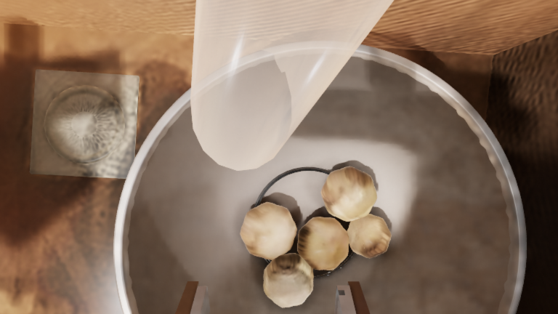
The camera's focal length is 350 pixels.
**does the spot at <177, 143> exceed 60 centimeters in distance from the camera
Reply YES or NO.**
NO

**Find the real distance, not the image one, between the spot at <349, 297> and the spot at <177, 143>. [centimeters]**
18.7 centimeters

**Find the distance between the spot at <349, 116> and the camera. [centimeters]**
30.1 centimeters

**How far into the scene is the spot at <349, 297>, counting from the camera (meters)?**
0.106 meters

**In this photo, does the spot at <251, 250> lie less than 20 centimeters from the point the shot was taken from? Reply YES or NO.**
NO

